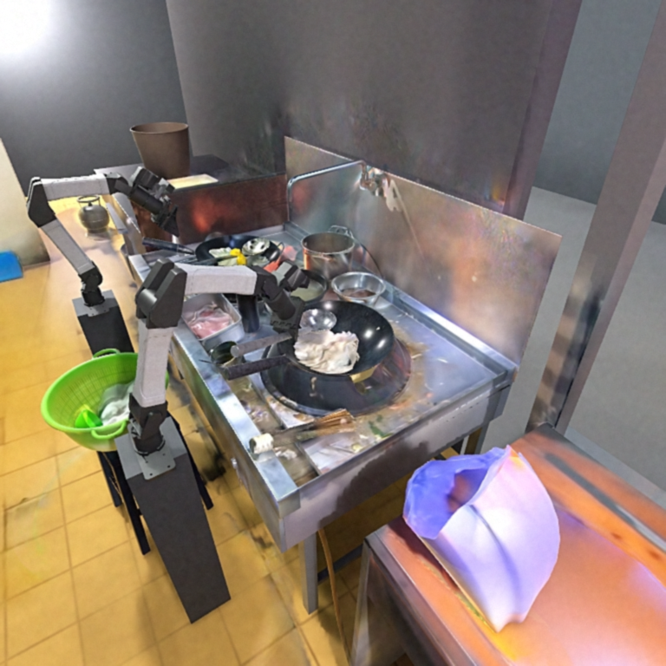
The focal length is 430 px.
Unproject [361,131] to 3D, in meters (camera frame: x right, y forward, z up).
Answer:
(0.120, 1.821, 0.860)

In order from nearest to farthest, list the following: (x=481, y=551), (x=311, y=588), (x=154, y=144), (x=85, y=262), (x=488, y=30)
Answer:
1. (x=481, y=551)
2. (x=488, y=30)
3. (x=311, y=588)
4. (x=85, y=262)
5. (x=154, y=144)

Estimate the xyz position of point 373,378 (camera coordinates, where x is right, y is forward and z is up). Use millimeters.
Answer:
(122, 1295, -138)

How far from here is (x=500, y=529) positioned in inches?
23.64

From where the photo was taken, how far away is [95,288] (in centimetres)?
152.7

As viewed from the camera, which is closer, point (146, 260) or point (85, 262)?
point (85, 262)

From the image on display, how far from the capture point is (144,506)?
40.79 inches

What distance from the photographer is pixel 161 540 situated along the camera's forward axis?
1.132m

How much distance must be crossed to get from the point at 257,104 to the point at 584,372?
237.3cm

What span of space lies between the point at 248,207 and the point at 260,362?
1250mm

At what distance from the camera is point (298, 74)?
2.076m

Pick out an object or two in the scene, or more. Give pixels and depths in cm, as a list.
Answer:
- black wok [346,316]: 150.3 cm
- long silver metal ladle [321,320]: 143.7 cm
- plastic bag [473,519]: 61.6 cm
- gas hose [344,644]: 130.0 cm
- bamboo wok brush [280,438]: 106.9 cm

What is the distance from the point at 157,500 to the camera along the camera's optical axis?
1.052 m

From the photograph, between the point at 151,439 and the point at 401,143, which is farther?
the point at 401,143

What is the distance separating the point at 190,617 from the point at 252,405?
0.744 metres

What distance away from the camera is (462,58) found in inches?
51.67

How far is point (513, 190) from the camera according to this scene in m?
1.344

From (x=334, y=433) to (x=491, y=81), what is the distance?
111.5 cm
